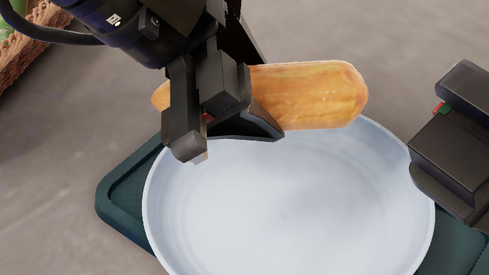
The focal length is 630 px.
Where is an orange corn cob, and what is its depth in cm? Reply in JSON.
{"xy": [322, 102], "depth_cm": 39.1}
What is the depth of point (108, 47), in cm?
60.9
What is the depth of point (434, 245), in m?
0.435
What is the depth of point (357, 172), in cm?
47.5
